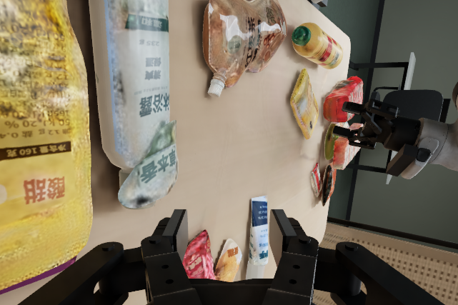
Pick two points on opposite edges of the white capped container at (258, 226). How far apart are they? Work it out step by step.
True size: about 13.0 cm
Opposite edges: (258, 197), (258, 265)
Apparent size = 265 - 197 = 68 px
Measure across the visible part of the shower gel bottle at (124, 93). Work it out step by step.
True size: about 6.3 cm
Opposite edges: (97, 95), (169, 91)
Apparent size = sqrt((169 - 97)^2 + (95 - 91)^2) = 72 px
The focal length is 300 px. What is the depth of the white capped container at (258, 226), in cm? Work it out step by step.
Distance from the camera = focal length * true size / apparent size = 300 * 13.0 / 68 = 57.4 cm
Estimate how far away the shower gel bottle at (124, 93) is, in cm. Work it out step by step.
Distance from the camera = focal length * true size / apparent size = 300 * 6.3 / 72 = 26.2 cm
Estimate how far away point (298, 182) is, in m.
0.782
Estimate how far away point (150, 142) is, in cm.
27.1
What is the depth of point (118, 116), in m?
0.247
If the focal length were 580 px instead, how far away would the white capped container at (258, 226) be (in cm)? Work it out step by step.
Distance from the camera = focal length * true size / apparent size = 580 * 13.0 / 68 = 110.9 cm
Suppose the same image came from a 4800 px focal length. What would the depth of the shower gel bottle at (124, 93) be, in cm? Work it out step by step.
Distance from the camera = focal length * true size / apparent size = 4800 * 6.3 / 72 = 420.0 cm
